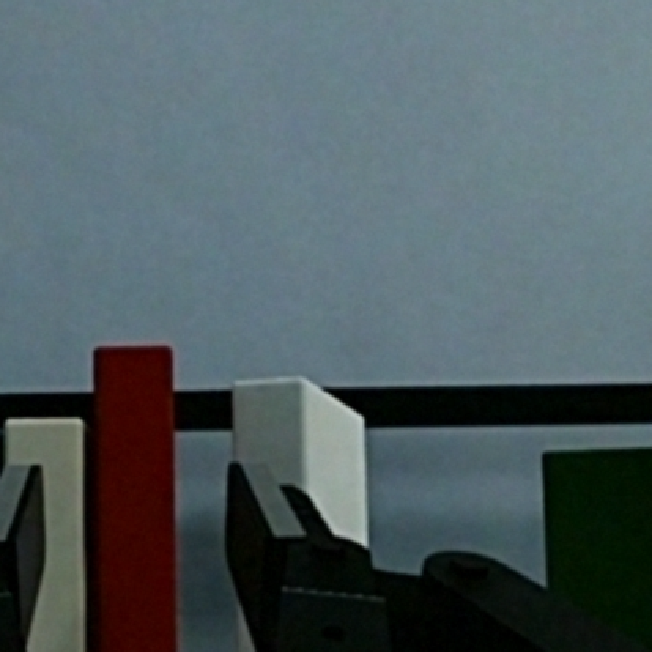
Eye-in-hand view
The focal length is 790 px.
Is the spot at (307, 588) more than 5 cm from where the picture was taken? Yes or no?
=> yes
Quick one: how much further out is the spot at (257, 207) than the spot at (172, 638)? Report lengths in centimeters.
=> 25.1 cm
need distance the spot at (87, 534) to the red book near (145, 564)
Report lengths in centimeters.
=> 2.2 cm
